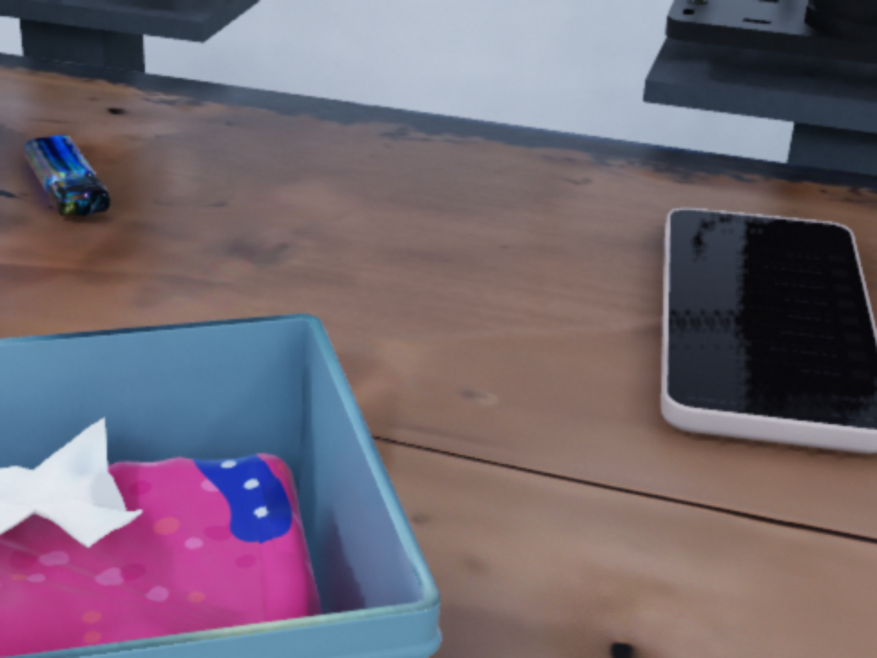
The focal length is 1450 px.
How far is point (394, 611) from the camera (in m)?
0.27
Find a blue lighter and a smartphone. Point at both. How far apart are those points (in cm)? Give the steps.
Blue lighter: at (75, 194), depth ≈ 60.9 cm
Smartphone: at (751, 314), depth ≈ 52.8 cm
Offset in the image plane ≈ 26.6 cm
Depth offset = 60.9 - 52.8 = 8.1 cm
Distance = √(offset in the image plane² + depth offset²) = √(26.6² + 8.1²) = 27.8 cm
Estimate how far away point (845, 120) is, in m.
0.73
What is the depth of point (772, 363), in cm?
49.8
